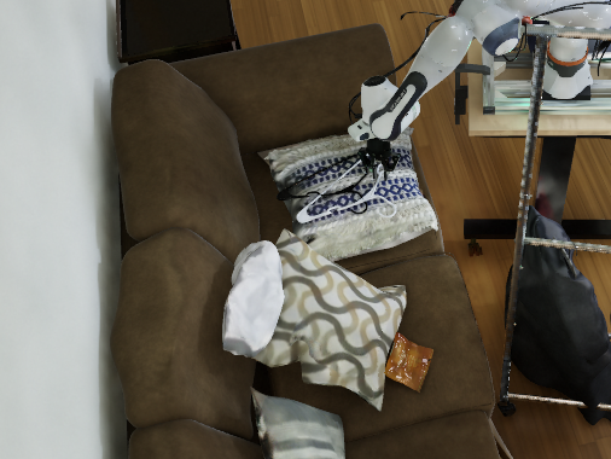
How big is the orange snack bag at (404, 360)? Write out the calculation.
Physical size ≈ 12.1 cm
Edge pixels: (390, 355), (428, 369)
Size in the image = √((428 - 390)² + (369 - 355)²) = 40 px
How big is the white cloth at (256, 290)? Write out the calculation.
Physical size ≈ 32.9 cm
Edge pixels: (243, 355), (267, 241)
Size in the image = √((267 - 243)² + (355 - 241)²) = 116 px
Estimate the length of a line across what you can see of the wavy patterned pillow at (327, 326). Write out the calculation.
Physical size ≈ 36.2 cm
Edge pixels: (306, 383), (349, 271)
Size in the image = √((349 - 306)² + (383 - 271)²) = 120 px
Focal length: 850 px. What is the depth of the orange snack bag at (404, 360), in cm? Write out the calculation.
Depth = focal length · physical size / size in the image = 850 · 12.1 / 40 = 257.1 cm
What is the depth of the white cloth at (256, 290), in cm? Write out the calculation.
Depth = focal length · physical size / size in the image = 850 · 32.9 / 116 = 241.1 cm
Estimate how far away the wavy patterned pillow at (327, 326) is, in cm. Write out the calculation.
Depth = focal length · physical size / size in the image = 850 · 36.2 / 120 = 256.4 cm
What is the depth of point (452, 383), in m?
2.466
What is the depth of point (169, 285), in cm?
227.7
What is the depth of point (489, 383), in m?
2.484
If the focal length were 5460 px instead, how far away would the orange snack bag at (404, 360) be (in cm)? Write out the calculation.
Depth = focal length · physical size / size in the image = 5460 · 12.1 / 40 = 1651.7 cm
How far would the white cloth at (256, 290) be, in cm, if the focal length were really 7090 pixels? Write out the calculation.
Depth = focal length · physical size / size in the image = 7090 · 32.9 / 116 = 2010.9 cm
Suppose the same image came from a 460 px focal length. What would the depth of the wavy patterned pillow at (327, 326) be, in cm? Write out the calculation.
Depth = focal length · physical size / size in the image = 460 · 36.2 / 120 = 138.8 cm
